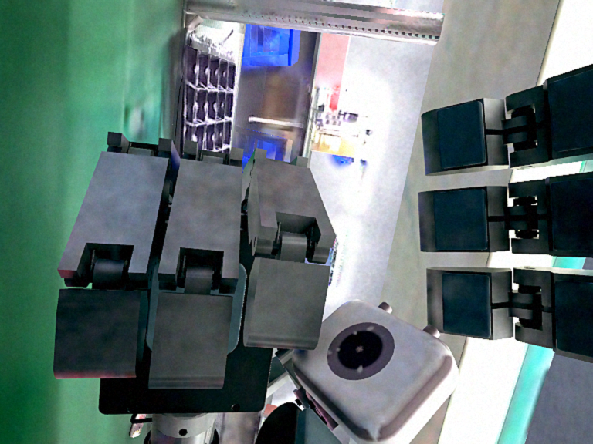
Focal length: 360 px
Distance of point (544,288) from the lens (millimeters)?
124 mm

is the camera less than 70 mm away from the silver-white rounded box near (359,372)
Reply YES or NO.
NO

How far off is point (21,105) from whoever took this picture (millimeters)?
408 mm

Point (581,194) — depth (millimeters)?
110 mm

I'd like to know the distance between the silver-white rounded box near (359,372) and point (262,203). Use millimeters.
66 mm

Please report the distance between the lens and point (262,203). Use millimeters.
131 mm

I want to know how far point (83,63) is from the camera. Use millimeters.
485 mm

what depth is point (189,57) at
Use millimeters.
742 mm

